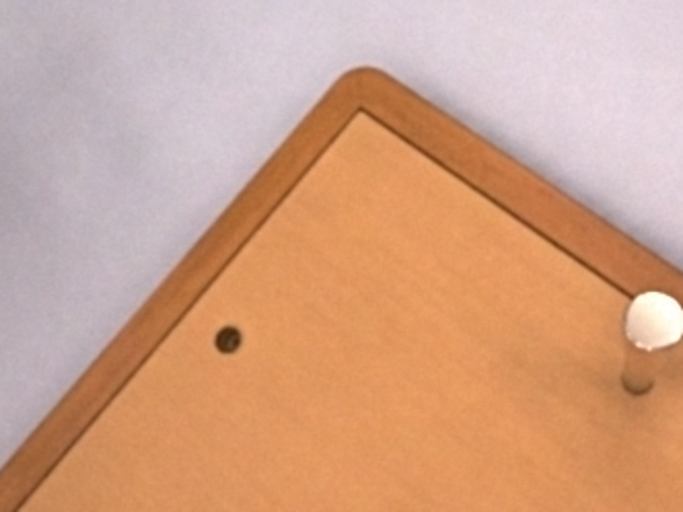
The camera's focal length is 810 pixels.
Question: How much further from the camera does the spot at column 214, row 169 appear to be than the spot at column 507, row 181? In inches, please. Number only.
Answer: 1.9

Question: In three-dimensional space, how far apart are the spot at column 145, row 130 and the spot at column 1, row 19? In inches, please. Number only.
Answer: 2.3

Question: Estimate how far from the lens the spot at column 188, row 72 is. In inches, please. Number only.
Answer: 8.4

Question: Say whether the spot at column 1, row 19 is located less than 20 inches from the camera that shot this. (Y/N)
Answer: Y

